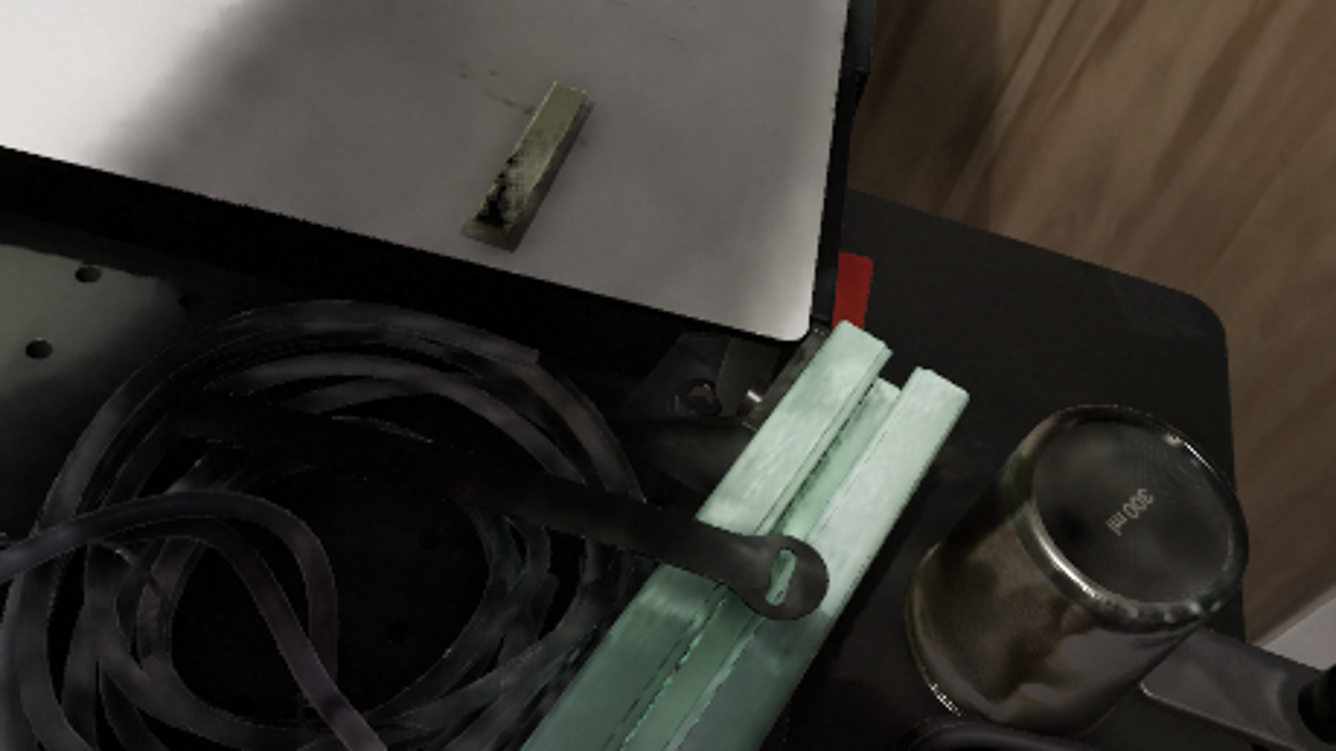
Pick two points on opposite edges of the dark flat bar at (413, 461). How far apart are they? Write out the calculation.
Real size ~ 14.8 cm
Edges: (186, 391), (826, 591)
Apparent size = sqrt((826 - 186)**2 + (591 - 391)**2) = 671 px
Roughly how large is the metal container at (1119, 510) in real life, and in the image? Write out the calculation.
Real size ~ 9.2 cm
Edges: (940, 705), (1199, 446)
Apparent size = sqrt((1199 - 940)**2 + (705 - 446)**2) = 366 px
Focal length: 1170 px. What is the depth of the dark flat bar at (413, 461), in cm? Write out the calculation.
Depth = focal length * real size / apparent size = 1170 * 14.8 / 671 = 25.8 cm
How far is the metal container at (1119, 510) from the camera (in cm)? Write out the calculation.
Depth = focal length * real size / apparent size = 1170 * 9.2 / 366 = 29.4 cm
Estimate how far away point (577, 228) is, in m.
0.28
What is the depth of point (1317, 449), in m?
0.96
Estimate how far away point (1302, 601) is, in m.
1.14
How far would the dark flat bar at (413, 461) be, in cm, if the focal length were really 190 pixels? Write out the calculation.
Depth = focal length * real size / apparent size = 190 * 14.8 / 671 = 4.2 cm
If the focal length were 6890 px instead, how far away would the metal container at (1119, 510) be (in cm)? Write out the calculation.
Depth = focal length * real size / apparent size = 6890 * 9.2 / 366 = 173.2 cm
